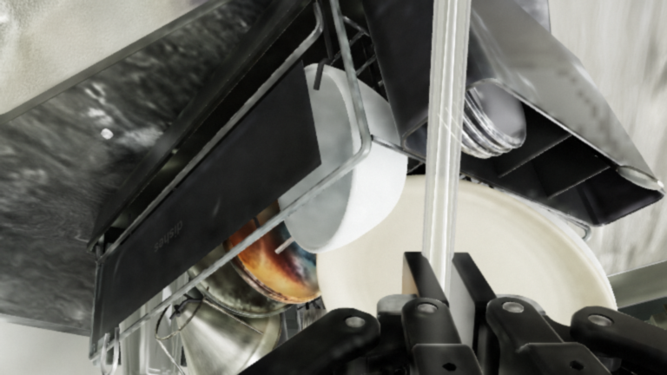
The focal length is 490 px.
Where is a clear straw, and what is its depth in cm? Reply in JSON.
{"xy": [449, 20], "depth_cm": 13.7}
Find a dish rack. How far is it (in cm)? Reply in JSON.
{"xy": [247, 154], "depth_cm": 32.7}
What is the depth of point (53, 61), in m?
0.423
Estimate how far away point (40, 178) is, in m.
0.487
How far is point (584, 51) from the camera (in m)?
1.801
